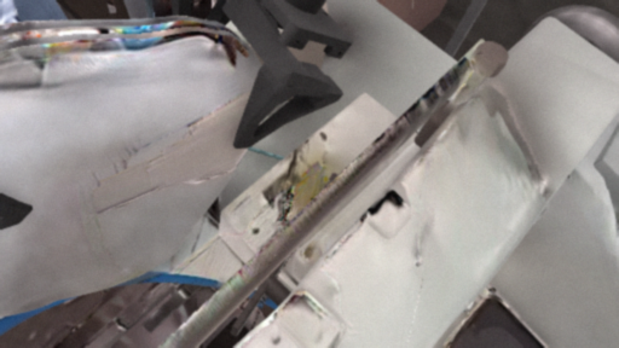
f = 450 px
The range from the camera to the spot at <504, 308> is 41.4 centimeters.
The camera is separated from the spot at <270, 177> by 44.6 centimeters.
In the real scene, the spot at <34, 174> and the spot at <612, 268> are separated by 36.7 centimeters, point to point.
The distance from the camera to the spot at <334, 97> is 29.6 centimeters.
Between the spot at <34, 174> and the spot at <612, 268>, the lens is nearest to the spot at <34, 174>.
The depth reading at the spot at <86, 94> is 22.5 centimeters.
